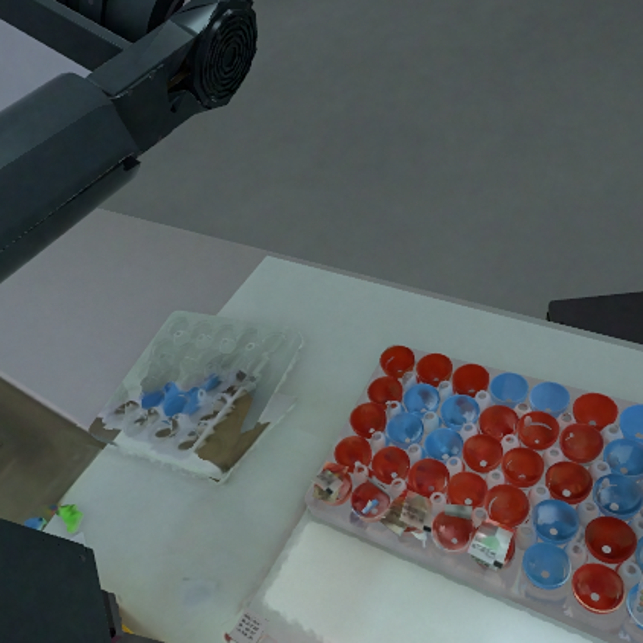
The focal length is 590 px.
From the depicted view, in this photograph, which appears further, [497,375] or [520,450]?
[497,375]

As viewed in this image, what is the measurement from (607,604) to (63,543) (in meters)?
0.33

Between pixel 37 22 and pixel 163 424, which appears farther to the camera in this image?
pixel 163 424

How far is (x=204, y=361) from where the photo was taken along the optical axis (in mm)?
607

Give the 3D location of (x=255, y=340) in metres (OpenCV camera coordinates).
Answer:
(-0.069, 0.021, 0.607)

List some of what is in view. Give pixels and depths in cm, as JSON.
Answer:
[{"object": "slip", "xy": [488, 546], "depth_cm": 38.2}, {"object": "white plastic rack", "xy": [177, 401], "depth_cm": 57.9}, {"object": "blue capsule", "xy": [544, 558], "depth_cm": 39.2}]

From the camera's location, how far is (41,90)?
0.25m

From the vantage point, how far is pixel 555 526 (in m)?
0.41

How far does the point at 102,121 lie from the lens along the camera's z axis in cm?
25.9

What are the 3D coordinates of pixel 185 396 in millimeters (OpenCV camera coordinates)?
(-137, 77, 580)

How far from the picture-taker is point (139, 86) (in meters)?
0.28

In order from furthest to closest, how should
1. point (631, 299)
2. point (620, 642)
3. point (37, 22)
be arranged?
1. point (631, 299)
2. point (620, 642)
3. point (37, 22)

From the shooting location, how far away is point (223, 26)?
0.31 meters

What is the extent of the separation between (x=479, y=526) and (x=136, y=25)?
366 mm

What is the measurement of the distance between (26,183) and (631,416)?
423mm

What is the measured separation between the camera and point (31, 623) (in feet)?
0.83

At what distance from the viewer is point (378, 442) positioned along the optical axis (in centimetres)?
46.3

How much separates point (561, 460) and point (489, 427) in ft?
0.20
